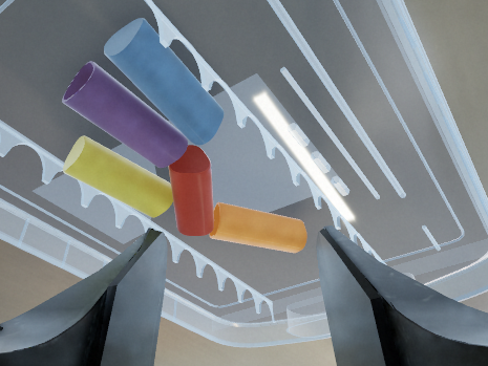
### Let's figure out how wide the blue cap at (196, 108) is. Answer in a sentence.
From the image, the width of the blue cap at (196, 108) is estimated at 1.2 centimeters.

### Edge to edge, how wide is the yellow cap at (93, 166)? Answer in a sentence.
A grasp on the yellow cap at (93, 166) requires a jaw opening of about 1.2 centimeters.

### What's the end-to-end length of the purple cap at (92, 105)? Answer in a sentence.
The physical length of the purple cap at (92, 105) comes to roughly 3.4 centimeters.

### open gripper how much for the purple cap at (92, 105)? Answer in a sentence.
The real width of the purple cap at (92, 105) is roughly 1.2 centimeters.

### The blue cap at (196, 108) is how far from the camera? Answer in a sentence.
The camera is separated from the blue cap at (196, 108) by 10.8 centimeters.

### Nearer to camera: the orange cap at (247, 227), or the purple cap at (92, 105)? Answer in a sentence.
In the depth comparison of the orange cap at (247, 227) and the purple cap at (92, 105), the closer one is the purple cap.

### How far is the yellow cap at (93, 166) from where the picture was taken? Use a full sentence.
The distance between the camera and the yellow cap at (93, 166) comes out to 12.3 centimeters.

